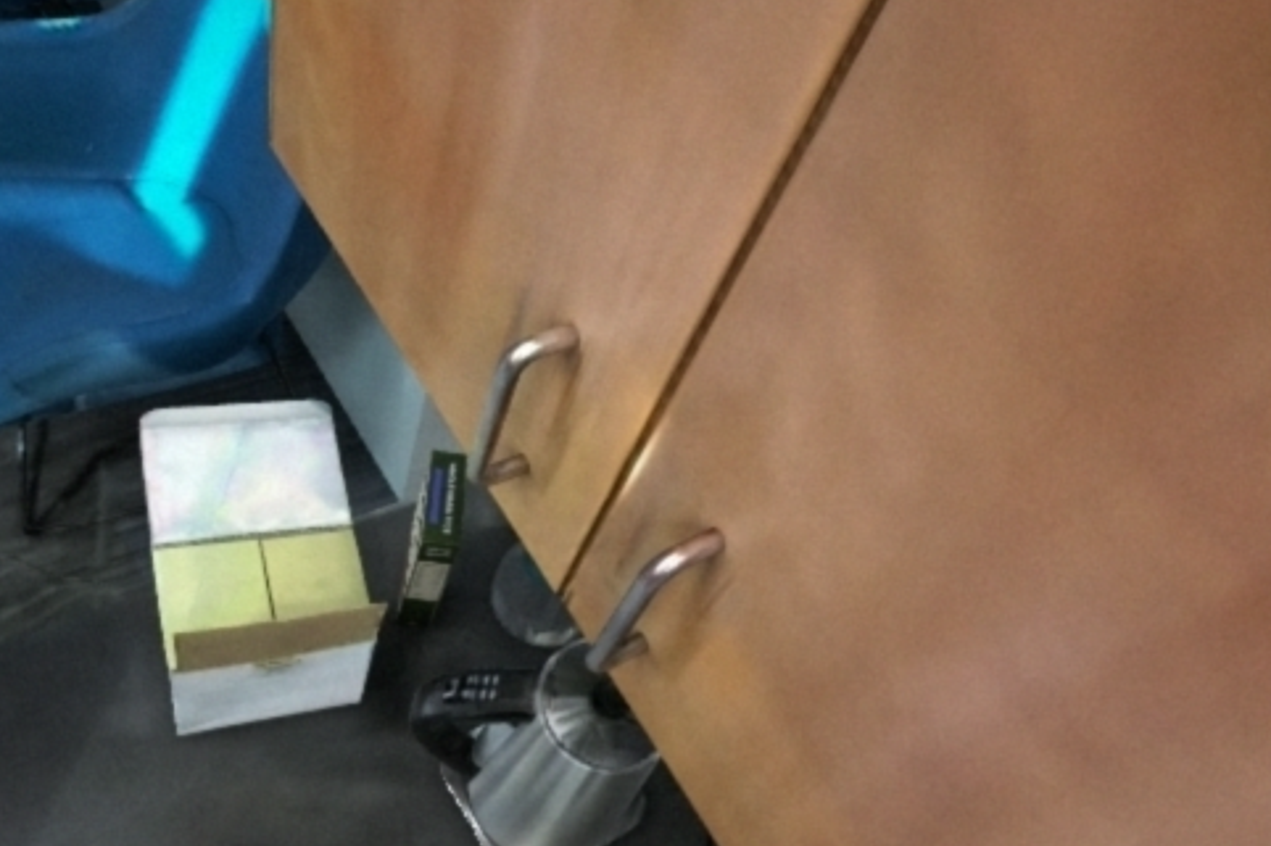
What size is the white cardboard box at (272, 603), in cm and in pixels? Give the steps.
Physical span ≈ 28.3 cm
Endpoints: (243, 403), (288, 714)
Span in pixels = sqrt((288 - 243)^2 + (714 - 403)^2) = 314 px
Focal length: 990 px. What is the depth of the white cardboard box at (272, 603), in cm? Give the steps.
Depth = focal length * physical span / span in pixels = 990 * 28.3 / 314 = 89.2 cm
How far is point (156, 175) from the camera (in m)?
1.821
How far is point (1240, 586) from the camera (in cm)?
23.2
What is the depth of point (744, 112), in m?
0.298
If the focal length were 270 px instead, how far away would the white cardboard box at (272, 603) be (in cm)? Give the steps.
Depth = focal length * physical span / span in pixels = 270 * 28.3 / 314 = 24.3 cm
